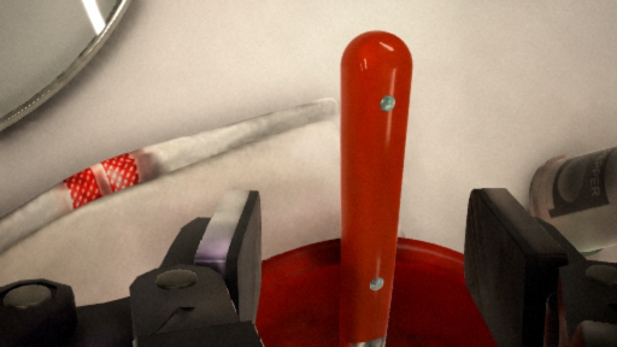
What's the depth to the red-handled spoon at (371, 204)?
The camera is 16.0 cm from the red-handled spoon at (371, 204).

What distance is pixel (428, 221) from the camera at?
It's 26.7 cm away.

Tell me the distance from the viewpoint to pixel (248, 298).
Depth: 10.8 cm.

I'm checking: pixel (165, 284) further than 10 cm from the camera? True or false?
false

